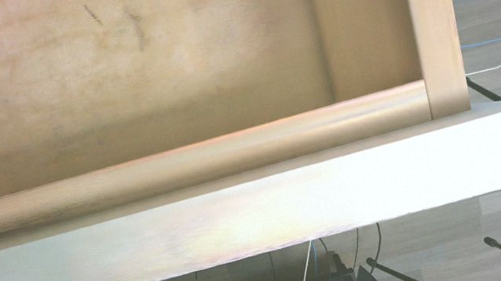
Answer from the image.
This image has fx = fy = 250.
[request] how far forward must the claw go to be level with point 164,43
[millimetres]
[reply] 95 mm from the fingertips.
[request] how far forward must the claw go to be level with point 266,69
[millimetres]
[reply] 92 mm from the fingertips.
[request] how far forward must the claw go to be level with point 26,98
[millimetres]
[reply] 84 mm from the fingertips.
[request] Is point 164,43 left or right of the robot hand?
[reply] Looks like left.
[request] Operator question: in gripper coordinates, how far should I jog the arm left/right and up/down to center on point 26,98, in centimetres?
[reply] Move 15.0 cm left and 6.2 cm up.
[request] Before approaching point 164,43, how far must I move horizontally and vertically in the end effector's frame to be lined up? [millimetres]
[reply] It's 61 mm left and 94 mm up.
